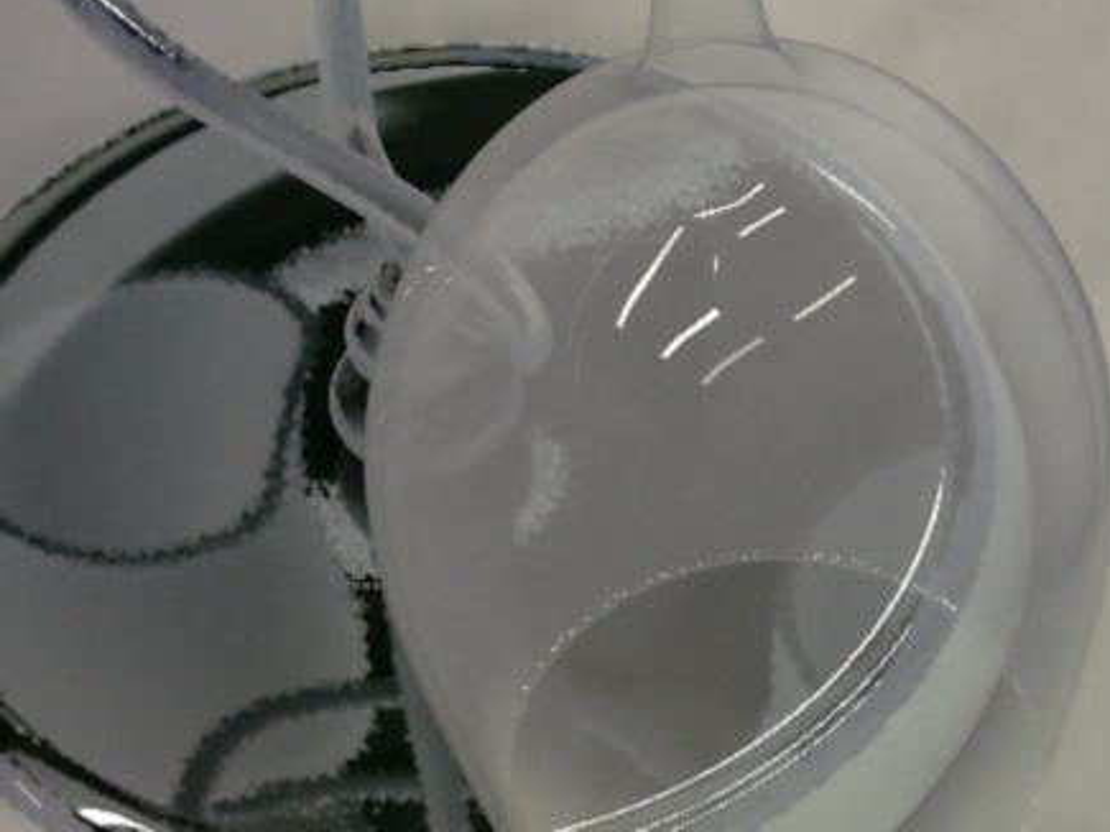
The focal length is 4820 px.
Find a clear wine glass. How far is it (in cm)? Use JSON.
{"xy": [649, 529], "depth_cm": 45.7}
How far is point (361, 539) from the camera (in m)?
0.593
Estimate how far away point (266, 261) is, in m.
0.624
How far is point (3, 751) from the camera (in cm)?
57.1
